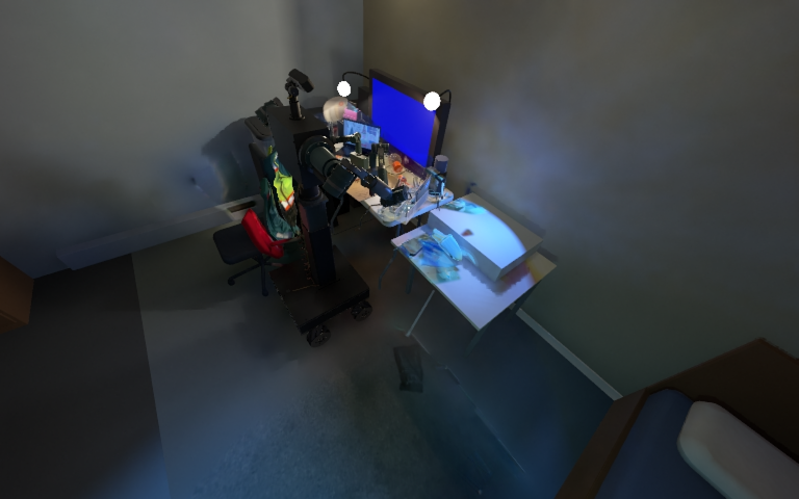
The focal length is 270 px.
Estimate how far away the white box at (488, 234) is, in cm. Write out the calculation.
Real size ≈ 61.5 cm
Opposite edges: (450, 202), (521, 262)
Size in pixels = √((521 - 450)² + (262 - 202)²) = 93 px
Depth = focal length · real size / size in pixels = 270 · 61.5 / 93 = 178.5 cm
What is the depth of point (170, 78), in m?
1.889
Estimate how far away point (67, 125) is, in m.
1.733
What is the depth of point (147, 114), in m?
1.931
